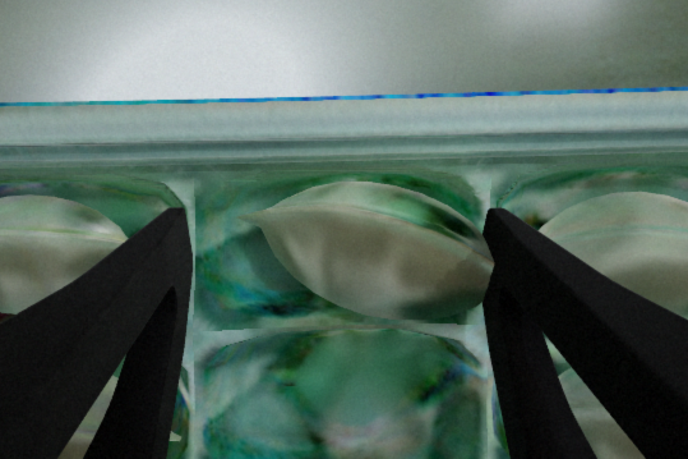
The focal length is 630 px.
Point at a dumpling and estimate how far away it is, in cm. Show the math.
Location: (430, 246)
Edges: (251, 212), (488, 282)
Span in pixels = sqrt((488 - 251)**2 + (282 - 212)**2) = 247 px
True span ~ 4.7 cm
Distance = focal length * true span / span in pixels = 630 * 4.7 / 247 = 12.0 cm
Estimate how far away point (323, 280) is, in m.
0.13
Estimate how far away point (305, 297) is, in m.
0.14
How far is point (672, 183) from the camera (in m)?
0.14
